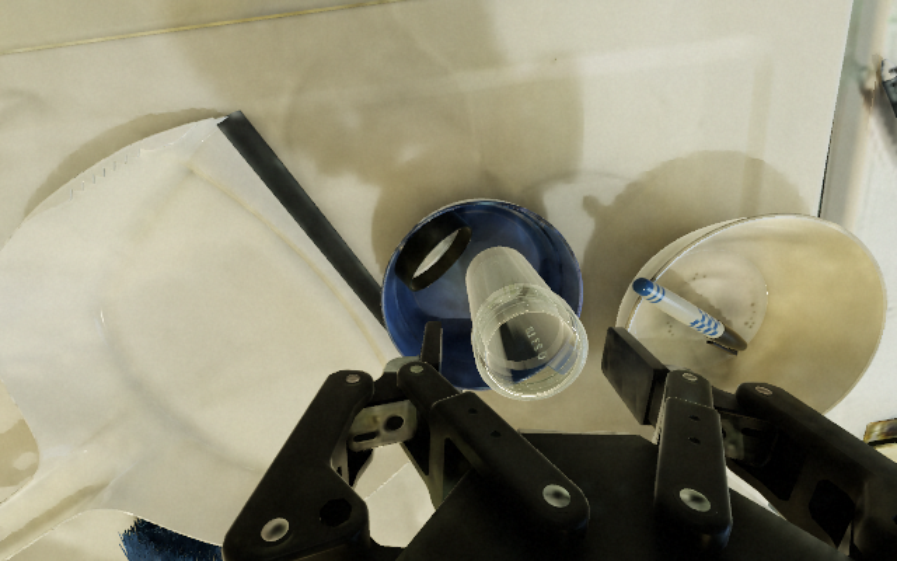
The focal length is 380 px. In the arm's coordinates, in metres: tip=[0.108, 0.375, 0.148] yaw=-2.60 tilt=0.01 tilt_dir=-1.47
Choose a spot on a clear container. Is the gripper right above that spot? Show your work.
Clear container: at (522, 337)
Going straight down, the gripper lands at: (498, 285)
Offset right in the image: about 0.007 m
Offset up in the image: about -0.015 m
Image right, in the arm's axes = (cos(yaw), sin(yaw)) = (cos(-2.60), sin(-2.60)) = (-0.857, -0.516)
Image up, in the arm's axes = (-sin(yaw), cos(yaw)) = (0.516, -0.857)
Move = offset right * image right + offset up * image up = 0.007 * (-0.857, -0.516) + (-0.015) * (0.516, -0.857) = (-0.014, 0.009) m
New position = tip + move = (0.108, 0.375) + (-0.014, 0.009) = (0.094, 0.384) m
Length of the move = sqrt((-0.014)^2 + 0.009^2) = 0.017 m
Lined up (within 0.02 m)? 0.017 < 0.02, so yes
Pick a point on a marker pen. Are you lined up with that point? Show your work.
Marker pen: at (688, 313)
Going straight down, the gripper lands at: (498, 285)
Offset right in the image: about 0.097 m
Offset up in the image: about 0.000 m
Image right, in the arm's axes = (cos(yaw), sin(yaw)) = (cos(-2.60), sin(-2.60)) = (-0.857, -0.516)
Image up, in the arm's axes = (-sin(yaw), cos(yaw)) = (0.516, -0.857)
Move = offset right * image right + offset up * image up = 0.097 * (-0.857, -0.516) + 0.000 * (0.516, -0.857) = (-0.083, -0.050) m
New position = tip + move = (0.108, 0.375) + (-0.083, -0.050) = (0.025, 0.325) m
Length of the move = sqrt((-0.083)^2 + (-0.050)^2) = 0.097 m
Lined up (within 0.02 m)? 0.097 >= 0.02, so no
